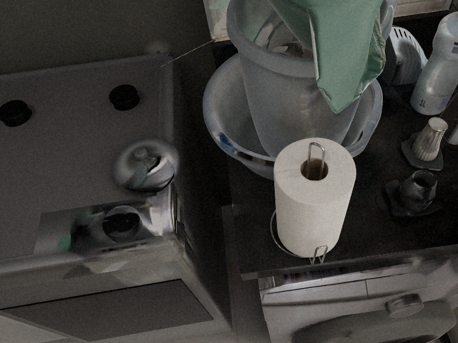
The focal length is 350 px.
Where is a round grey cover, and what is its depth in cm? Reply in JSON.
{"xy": [138, 168], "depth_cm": 75.2}
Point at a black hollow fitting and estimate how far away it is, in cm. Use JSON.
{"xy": [397, 191], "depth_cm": 73.7}
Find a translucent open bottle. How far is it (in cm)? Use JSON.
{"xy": [444, 67], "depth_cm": 75.2}
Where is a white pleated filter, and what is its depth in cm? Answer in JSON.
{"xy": [419, 152], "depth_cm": 78.3}
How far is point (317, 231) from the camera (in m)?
0.576
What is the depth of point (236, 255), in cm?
169.4
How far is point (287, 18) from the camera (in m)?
0.443
